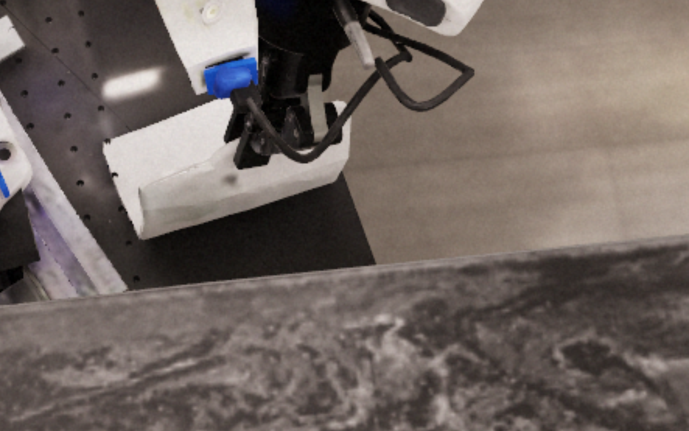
Is the spot at (114,182) farther from the camera than the spot at (164,5)?
yes
Would the spot at (196,150) be farther from the viewpoint than the spot at (232,39)?
yes
Which of these is closer to the viewer: the spot at (223,5) or the spot at (115,184)?
the spot at (223,5)
What is the depth value of the spot at (22,165)?
approx. 87.4 cm
Measure the straight-line distance from the spot at (232,39) to the spot at (223,5).
approx. 1.9 cm
